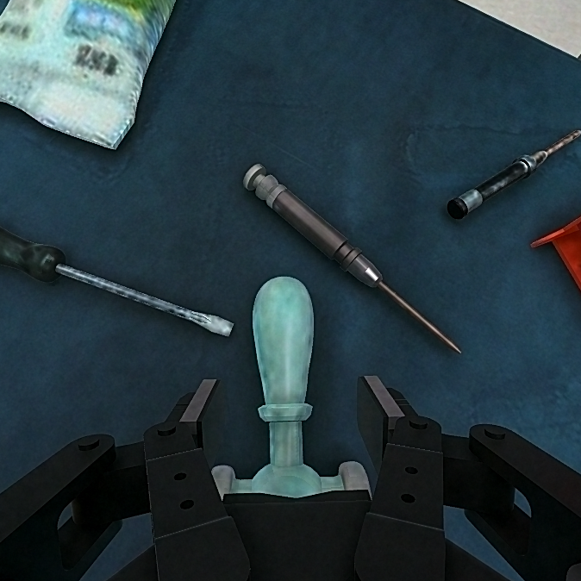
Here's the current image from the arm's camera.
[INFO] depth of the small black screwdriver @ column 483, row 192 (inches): 9.4
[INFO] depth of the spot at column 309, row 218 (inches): 8.9
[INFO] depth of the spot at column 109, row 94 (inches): 9.6
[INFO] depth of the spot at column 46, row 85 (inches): 9.7
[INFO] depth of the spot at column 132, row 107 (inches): 9.7
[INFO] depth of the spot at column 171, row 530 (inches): 2.5
